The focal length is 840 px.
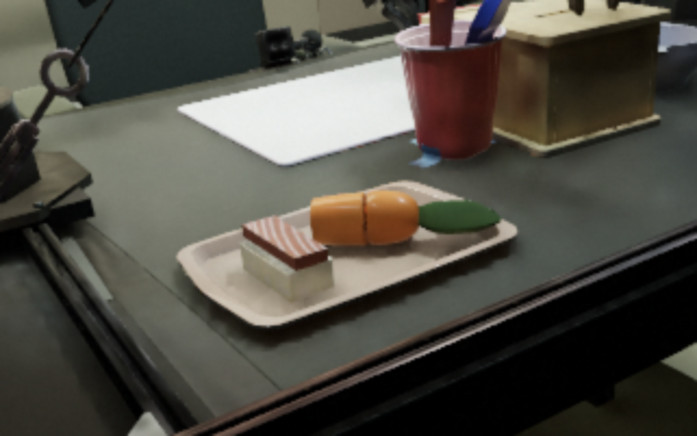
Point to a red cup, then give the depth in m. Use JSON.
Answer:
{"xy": [444, 100], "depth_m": 0.750}

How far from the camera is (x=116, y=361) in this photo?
476 mm

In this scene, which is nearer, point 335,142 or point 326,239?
point 326,239

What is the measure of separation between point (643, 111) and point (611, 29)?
0.342 ft

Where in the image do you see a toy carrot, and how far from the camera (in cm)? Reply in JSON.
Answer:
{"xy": [457, 215], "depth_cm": 60.3}

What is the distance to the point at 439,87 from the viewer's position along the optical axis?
744mm

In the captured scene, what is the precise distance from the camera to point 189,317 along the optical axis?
21.89 inches

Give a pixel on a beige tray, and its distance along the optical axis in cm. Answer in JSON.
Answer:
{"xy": [357, 276], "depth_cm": 58.2}

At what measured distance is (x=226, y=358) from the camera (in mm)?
505

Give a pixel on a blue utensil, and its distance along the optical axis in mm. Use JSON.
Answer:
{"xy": [489, 11], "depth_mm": 705}

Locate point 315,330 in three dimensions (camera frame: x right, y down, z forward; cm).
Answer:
(-2.0, 7.1, 52.5)

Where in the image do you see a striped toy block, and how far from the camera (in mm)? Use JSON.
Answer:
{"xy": [270, 265], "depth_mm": 567}

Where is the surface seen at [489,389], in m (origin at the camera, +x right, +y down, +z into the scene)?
(0.082, 0.099, 0.482)

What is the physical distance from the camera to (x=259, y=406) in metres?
0.424

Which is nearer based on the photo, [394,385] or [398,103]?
[394,385]

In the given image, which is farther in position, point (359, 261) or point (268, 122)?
point (268, 122)

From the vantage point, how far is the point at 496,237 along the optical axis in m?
0.600

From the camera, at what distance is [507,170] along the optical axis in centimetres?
75.4

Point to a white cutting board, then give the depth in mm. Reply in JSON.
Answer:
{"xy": [335, 105], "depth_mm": 974}

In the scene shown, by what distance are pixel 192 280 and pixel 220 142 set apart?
1.128ft

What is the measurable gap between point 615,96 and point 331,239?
34.6 cm

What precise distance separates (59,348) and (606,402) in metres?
1.342

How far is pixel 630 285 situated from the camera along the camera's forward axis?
536 mm
